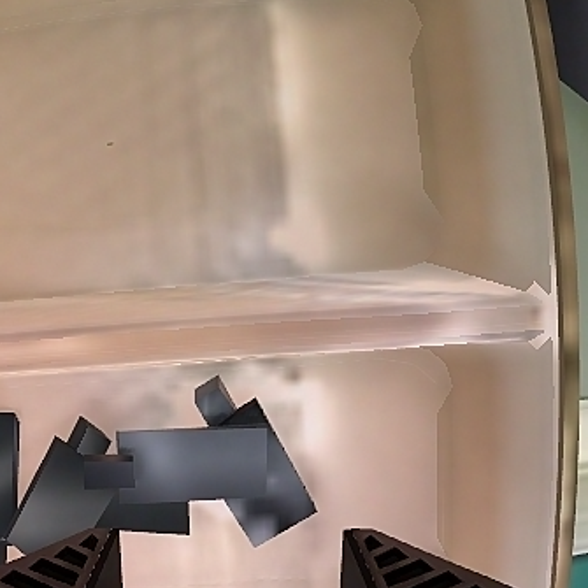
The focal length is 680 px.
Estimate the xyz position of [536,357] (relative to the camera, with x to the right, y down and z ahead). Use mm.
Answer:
(41, 10, 110)

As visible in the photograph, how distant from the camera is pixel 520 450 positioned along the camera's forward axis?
0.116 metres

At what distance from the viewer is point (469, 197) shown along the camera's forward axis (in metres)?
0.129

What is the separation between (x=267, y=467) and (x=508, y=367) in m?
0.054

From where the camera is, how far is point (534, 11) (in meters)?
0.102

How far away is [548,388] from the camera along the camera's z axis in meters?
0.108

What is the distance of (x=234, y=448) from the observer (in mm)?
134

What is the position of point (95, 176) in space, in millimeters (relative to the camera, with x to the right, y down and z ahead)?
(-42, -25, 138)

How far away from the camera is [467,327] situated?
106 mm

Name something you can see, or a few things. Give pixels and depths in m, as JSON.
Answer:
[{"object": "dark rectangular block", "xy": [271, 515], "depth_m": 0.142}]

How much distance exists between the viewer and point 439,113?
0.138m

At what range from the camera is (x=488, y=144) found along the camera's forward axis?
0.119m

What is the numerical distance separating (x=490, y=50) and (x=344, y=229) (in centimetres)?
4.9
